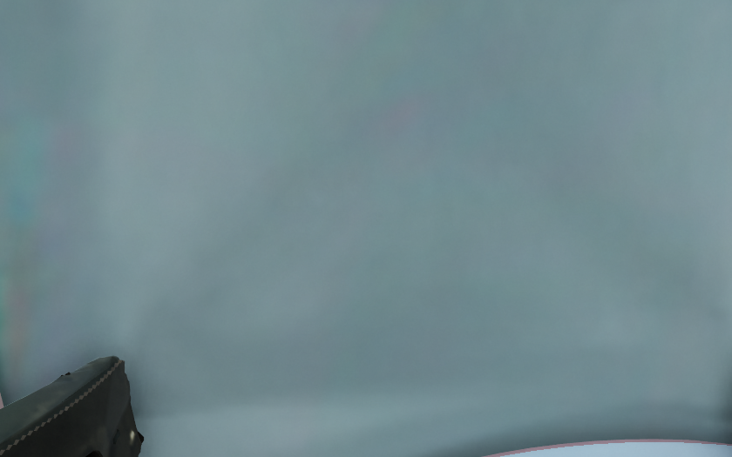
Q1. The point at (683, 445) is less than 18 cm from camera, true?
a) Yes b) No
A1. a)

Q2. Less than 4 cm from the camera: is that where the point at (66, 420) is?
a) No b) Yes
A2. a)

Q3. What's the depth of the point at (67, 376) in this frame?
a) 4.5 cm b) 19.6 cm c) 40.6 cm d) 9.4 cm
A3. d)

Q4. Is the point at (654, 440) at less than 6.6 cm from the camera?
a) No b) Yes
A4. a)

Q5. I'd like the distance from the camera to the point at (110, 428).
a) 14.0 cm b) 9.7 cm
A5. b)

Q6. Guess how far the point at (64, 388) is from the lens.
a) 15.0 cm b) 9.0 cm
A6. b)

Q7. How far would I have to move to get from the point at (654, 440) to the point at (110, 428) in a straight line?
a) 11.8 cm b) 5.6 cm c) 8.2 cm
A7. c)

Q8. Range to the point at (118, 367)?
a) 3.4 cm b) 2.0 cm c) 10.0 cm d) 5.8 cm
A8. c)

